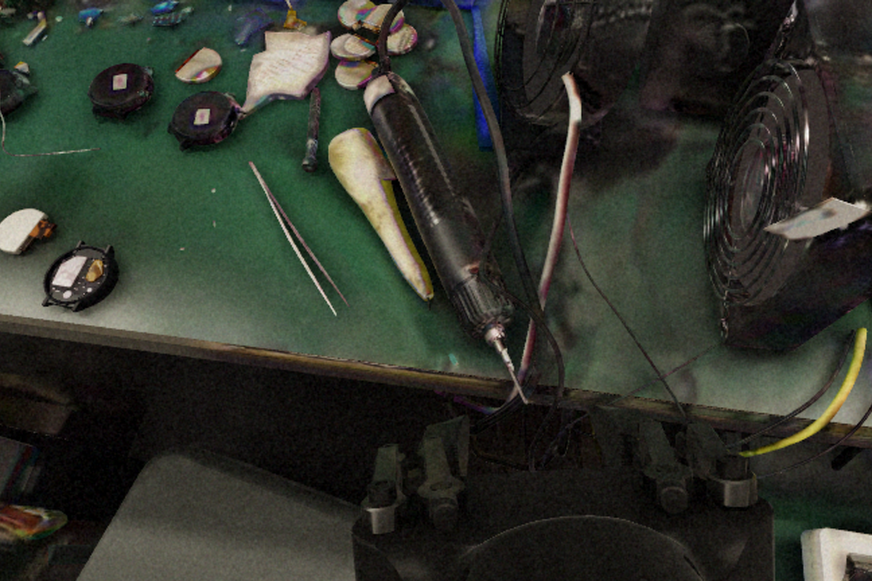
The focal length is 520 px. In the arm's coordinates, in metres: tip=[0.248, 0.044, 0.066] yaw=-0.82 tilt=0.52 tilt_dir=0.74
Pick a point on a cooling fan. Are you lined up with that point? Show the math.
Cooling fan: at (817, 201)
Going straight down, the gripper lands at: (523, 463)
Gap right in the picture ~ 0.131 m
Gap up in the picture ~ 0.076 m
Picture right, in the arm's axes = (cos(yaw), sin(yaw)) = (cos(-0.82), sin(-0.82)) = (0.682, -0.731)
Picture up, in the arm's axes = (-sin(yaw), cos(yaw)) = (0.731, 0.682)
Move = gap right * picture right + gap up * picture up = 0.131 * (0.682, -0.731) + 0.076 * (0.731, 0.682) = (0.145, -0.044) m
Goal = tip + move = (0.248, 0.044) + (0.145, -0.044) = (0.393, 0.000) m
Length of the move = sqrt(0.145**2 + (-0.044)**2) = 0.152 m
Lined up (within 0.02 m)? 0.152 >= 0.02, so no
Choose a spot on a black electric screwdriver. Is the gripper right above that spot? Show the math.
Black electric screwdriver: at (435, 205)
Going straight down, the gripper lands at: (523, 463)
Gap right in the picture ~ -0.041 m
Gap up in the picture ~ 0.132 m
Picture right, in the arm's axes = (cos(yaw), sin(yaw)) = (cos(-0.82), sin(-0.82)) = (0.682, -0.731)
Picture up, in the arm's axes = (-sin(yaw), cos(yaw)) = (0.731, 0.682)
Move = gap right * picture right + gap up * picture up = -0.041 * (0.682, -0.731) + 0.132 * (0.731, 0.682) = (0.069, 0.120) m
Goal = tip + move = (0.248, 0.044) + (0.069, 0.120) = (0.317, 0.164) m
Length of the move = sqrt(0.069**2 + 0.120**2) = 0.138 m
Lined up (within 0.02 m)? 0.138 >= 0.02, so no
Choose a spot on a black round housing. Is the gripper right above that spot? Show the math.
Black round housing: at (194, 127)
Going straight down, the gripper lands at: (523, 463)
Gap right in the picture ~ -0.215 m
Gap up in the picture ~ 0.233 m
Picture right, in the arm's axes = (cos(yaw), sin(yaw)) = (cos(-0.82), sin(-0.82)) = (0.682, -0.731)
Picture up, in the arm's axes = (-sin(yaw), cos(yaw)) = (0.731, 0.682)
Move = gap right * picture right + gap up * picture up = -0.215 * (0.682, -0.731) + 0.233 * (0.731, 0.682) = (0.024, 0.316) m
Goal = tip + move = (0.248, 0.044) + (0.024, 0.316) = (0.272, 0.360) m
Length of the move = sqrt(0.024**2 + 0.316**2) = 0.317 m
Lined up (within 0.02 m)? 0.317 >= 0.02, so no
